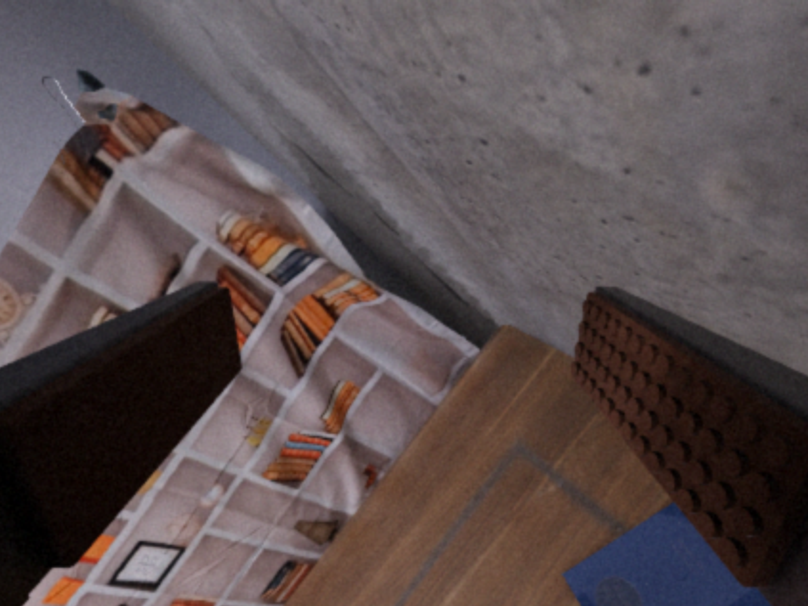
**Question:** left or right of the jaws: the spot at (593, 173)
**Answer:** right

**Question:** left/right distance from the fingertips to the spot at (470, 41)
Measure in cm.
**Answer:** 4.7 centimeters right

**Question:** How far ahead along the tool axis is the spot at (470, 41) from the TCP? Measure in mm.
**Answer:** 274 millimeters

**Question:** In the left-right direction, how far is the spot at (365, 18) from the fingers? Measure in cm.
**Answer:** 4.0 centimeters left

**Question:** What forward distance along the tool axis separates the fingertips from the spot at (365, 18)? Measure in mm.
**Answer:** 358 millimeters

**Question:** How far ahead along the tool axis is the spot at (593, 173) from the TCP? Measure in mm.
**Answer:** 273 millimeters

